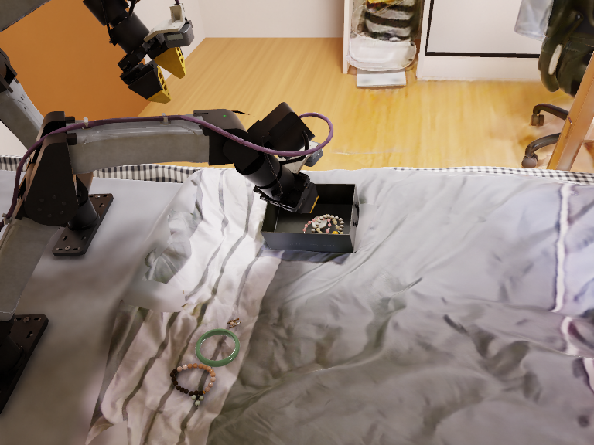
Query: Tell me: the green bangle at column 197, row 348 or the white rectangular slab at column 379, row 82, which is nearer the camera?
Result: green bangle
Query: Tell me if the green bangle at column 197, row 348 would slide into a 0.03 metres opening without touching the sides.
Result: No
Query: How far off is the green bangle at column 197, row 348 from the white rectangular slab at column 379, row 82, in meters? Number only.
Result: 2.23
